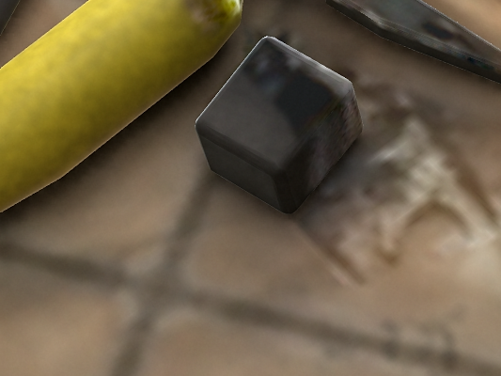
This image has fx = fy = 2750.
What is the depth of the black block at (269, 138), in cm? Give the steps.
Actual size ≈ 3.2 cm
Edges: (233, 183), (326, 67)
Size in the image = √((326 - 233)² + (183 - 67)²) = 149 px
Depth = focal length · actual size / size in the image = 2750 · 3.2 / 149 = 59.1 cm
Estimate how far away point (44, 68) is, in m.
0.578
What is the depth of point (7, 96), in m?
0.575
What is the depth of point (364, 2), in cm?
59.8
